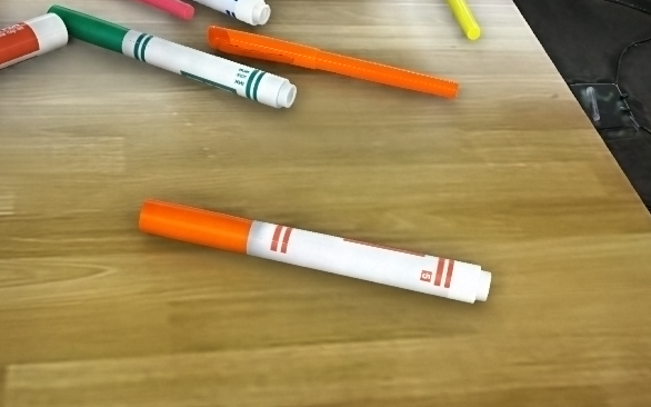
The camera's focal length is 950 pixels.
| camera depth of point (633, 78) | 207.7 cm |
| point (219, 390) observed depth | 32.8 cm |
| point (583, 208) depth (from camera) | 42.7 cm |
| depth reading for point (470, 106) | 48.7 cm |
